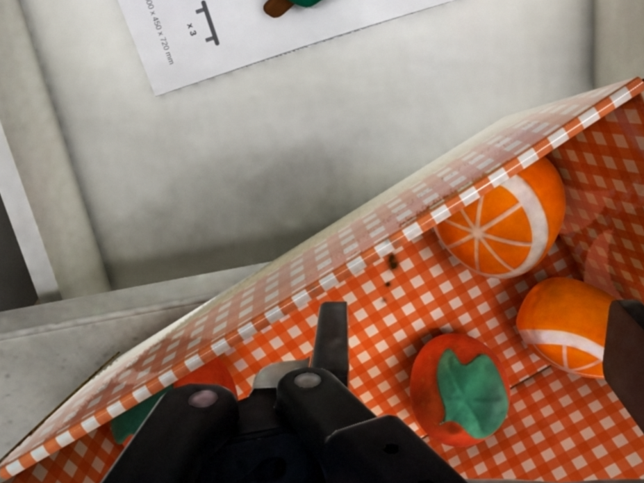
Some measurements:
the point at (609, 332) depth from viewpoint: 162 millimeters
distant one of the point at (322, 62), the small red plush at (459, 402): the point at (322, 62)
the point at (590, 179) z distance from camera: 265 millimeters
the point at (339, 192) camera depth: 477 millimeters
